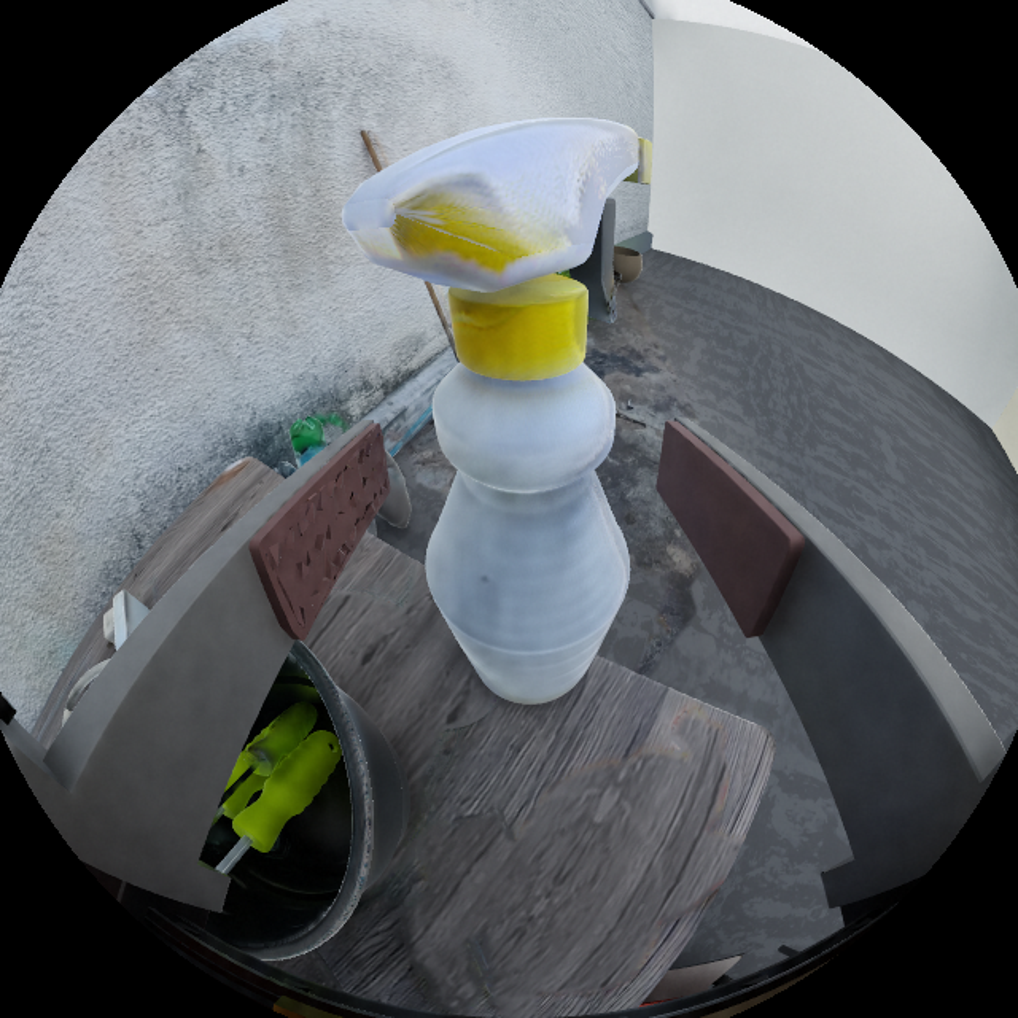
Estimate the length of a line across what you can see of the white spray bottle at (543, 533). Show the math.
True size ≈ 6.5 cm
Opposite edges: (432, 533), (621, 533)
Size in pixels = 621 − 432 = 189 px
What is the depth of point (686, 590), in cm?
101.4
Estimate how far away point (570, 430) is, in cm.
7.7
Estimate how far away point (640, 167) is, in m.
0.064
